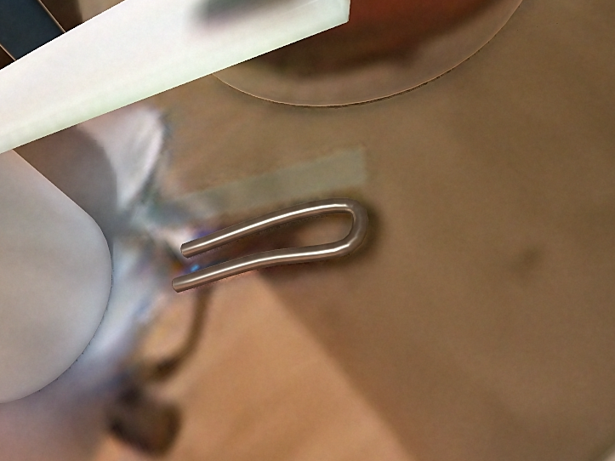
Camera-to-spot at pixel (99, 255) range?
~19.3 cm
Give me the range from the camera to the spot at pixel (77, 100).
~6.9 cm
How much distance separates the camera from the spot at pixel (71, 355)?
~18.5 cm
What's nearer the camera in this picture, the spot at pixel (411, 18) or the spot at pixel (182, 8)?
the spot at pixel (182, 8)
Checking: how far is the spot at pixel (12, 363) from my camera right now?
~16.1 cm
